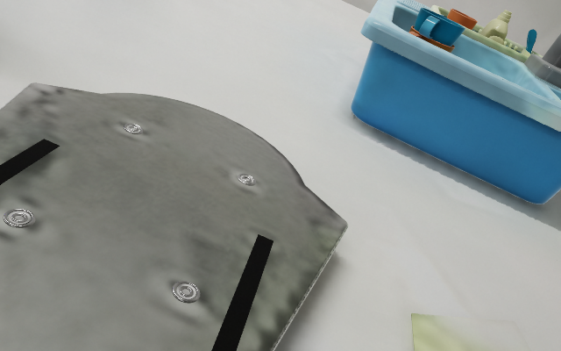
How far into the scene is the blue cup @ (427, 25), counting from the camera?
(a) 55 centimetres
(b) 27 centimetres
(a)

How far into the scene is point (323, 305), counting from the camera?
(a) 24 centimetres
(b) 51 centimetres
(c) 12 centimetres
(a)

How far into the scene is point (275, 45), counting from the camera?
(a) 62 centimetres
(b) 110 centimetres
(a)

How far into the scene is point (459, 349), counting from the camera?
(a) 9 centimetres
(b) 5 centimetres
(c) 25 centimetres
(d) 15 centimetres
(c)

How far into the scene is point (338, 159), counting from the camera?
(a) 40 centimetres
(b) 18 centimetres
(a)

